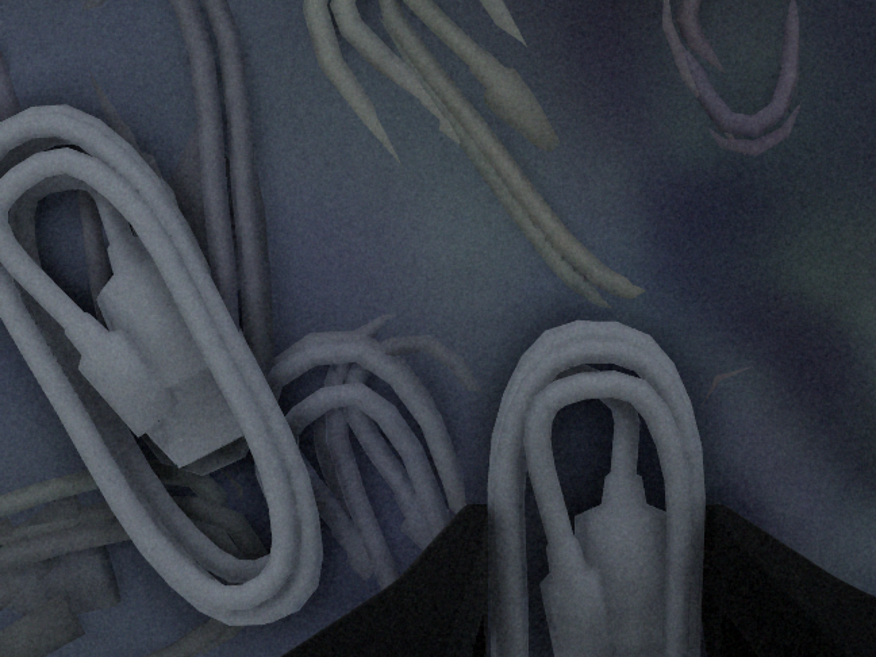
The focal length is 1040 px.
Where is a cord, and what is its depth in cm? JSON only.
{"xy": [609, 592], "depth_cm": 13.3}
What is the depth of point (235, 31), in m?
0.143
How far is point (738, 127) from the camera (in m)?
0.148
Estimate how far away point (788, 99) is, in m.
0.148
